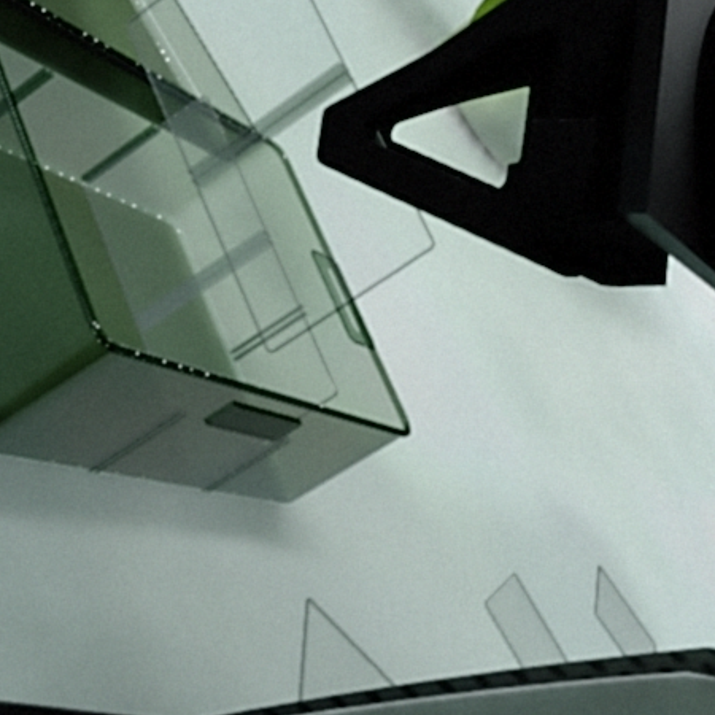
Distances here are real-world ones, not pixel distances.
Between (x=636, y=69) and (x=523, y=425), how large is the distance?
1.617 ft

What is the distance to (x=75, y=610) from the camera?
35.8cm

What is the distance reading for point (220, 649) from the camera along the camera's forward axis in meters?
0.404

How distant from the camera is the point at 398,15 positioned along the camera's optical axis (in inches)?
41.79

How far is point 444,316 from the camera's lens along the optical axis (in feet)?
2.458

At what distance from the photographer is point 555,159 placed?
0.290 m

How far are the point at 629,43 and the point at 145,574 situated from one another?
18.2 centimetres

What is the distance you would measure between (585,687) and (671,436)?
0.842 m

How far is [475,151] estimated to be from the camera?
1.032 metres

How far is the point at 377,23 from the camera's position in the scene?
989mm

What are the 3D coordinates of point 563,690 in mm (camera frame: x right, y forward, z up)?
(34, 248, -54)

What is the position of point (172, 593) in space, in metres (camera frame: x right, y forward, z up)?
(-0.049, 0.398, -0.062)

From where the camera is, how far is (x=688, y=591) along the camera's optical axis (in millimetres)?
868

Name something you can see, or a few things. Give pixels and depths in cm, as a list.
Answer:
- long clear divider [226, 107]: 38.7 cm
- clear plastic box [5, 150]: 35.2 cm
